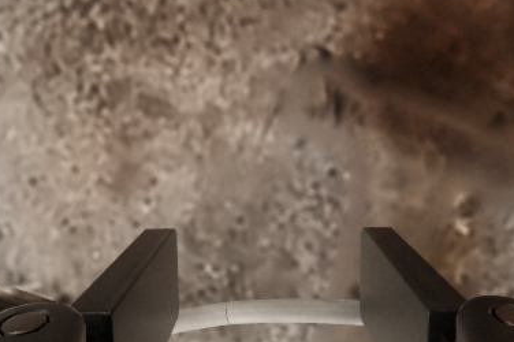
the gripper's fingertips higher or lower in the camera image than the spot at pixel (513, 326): higher
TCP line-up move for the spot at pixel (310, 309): right by 0.012 m, down by 0.020 m
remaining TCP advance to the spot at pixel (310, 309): 0.017 m
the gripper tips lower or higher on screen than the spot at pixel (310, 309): higher
